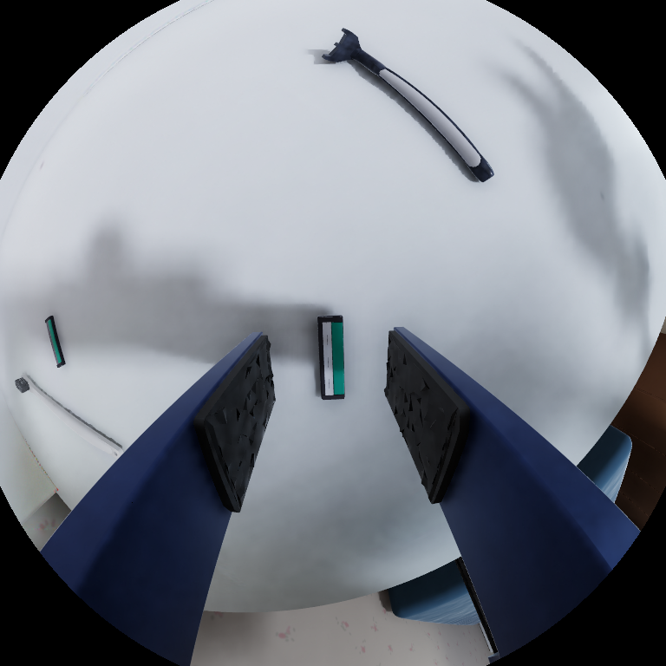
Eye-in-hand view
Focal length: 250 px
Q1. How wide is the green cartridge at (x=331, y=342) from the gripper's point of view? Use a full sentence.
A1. A grasp on the green cartridge at (x=331, y=342) requires a jaw opening of about 1.1 cm.

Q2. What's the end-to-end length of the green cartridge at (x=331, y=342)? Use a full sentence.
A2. From one end to the other, the green cartridge at (x=331, y=342) is roughly 3.8 cm.

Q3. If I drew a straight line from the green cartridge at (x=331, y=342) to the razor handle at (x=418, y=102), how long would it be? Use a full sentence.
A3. In the real scene, the green cartridge at (x=331, y=342) and the razor handle at (x=418, y=102) are separated by 12.9 cm, point to point.

